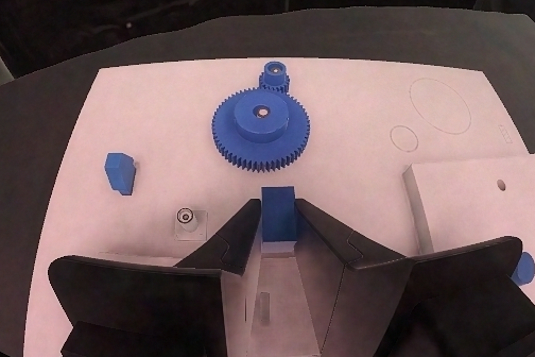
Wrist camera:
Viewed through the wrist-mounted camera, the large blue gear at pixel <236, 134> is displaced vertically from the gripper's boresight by 11 mm up.
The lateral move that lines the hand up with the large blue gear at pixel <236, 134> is 17 mm left.
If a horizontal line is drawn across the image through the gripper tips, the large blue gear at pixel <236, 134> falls above it.
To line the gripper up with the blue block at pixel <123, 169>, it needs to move 79 mm left.
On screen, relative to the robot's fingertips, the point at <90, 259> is lower.
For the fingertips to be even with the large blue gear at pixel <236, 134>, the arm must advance 73 mm.
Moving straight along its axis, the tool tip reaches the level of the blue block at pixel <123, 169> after 43 mm.
